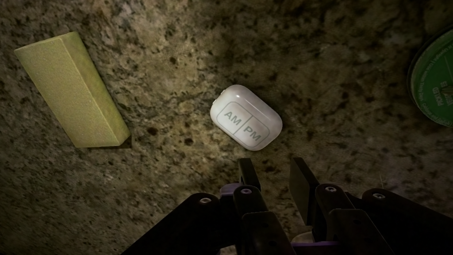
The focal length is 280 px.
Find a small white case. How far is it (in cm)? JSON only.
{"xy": [243, 109], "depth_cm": 22.9}
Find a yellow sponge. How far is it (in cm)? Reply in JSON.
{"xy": [71, 74], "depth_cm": 26.3}
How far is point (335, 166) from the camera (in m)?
0.259
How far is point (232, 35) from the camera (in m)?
0.221
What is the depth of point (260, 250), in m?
0.082
